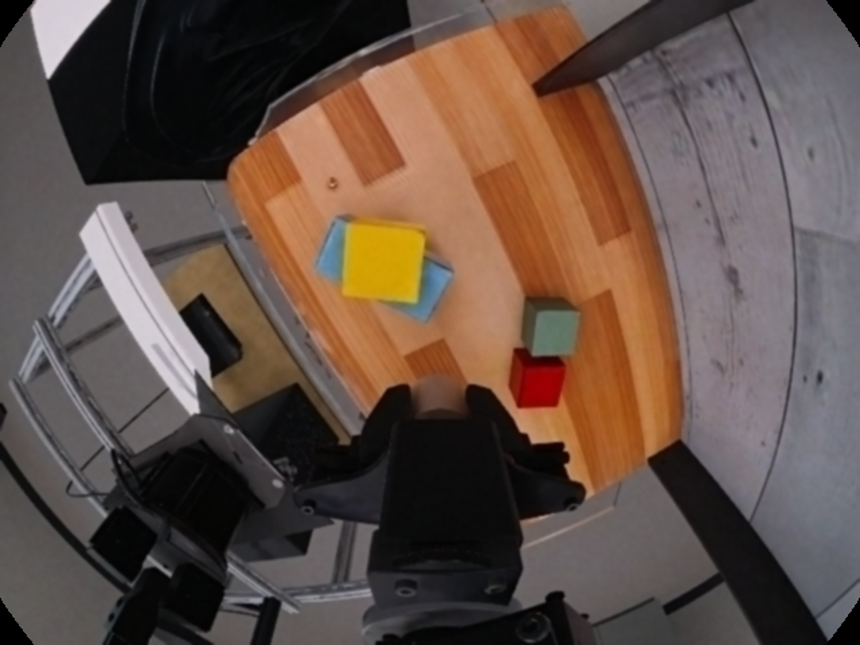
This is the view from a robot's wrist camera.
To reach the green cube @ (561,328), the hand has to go right.
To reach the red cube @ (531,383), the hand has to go right.
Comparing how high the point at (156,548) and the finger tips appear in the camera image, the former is lower.
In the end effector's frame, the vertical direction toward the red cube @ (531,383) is down.
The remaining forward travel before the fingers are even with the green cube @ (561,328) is 0.045 m.
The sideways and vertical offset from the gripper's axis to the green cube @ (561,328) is 0.074 m to the right and 0.021 m up.
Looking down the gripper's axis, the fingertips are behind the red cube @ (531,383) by 0.044 m.
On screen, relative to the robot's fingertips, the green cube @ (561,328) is higher.
